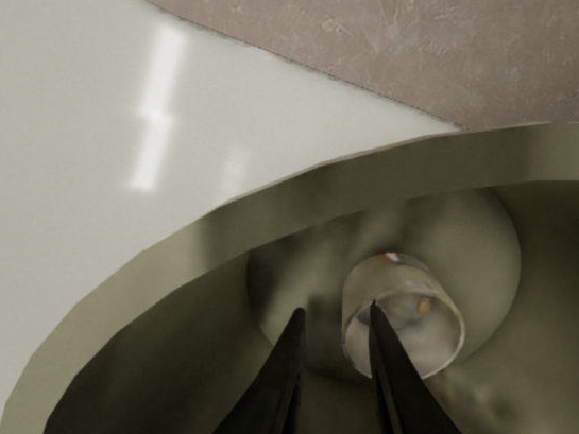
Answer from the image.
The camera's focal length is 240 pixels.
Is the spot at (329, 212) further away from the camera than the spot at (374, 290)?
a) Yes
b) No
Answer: b
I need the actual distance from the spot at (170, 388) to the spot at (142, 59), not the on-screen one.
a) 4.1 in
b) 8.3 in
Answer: a
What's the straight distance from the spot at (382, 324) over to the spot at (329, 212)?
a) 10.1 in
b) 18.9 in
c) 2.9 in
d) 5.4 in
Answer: c
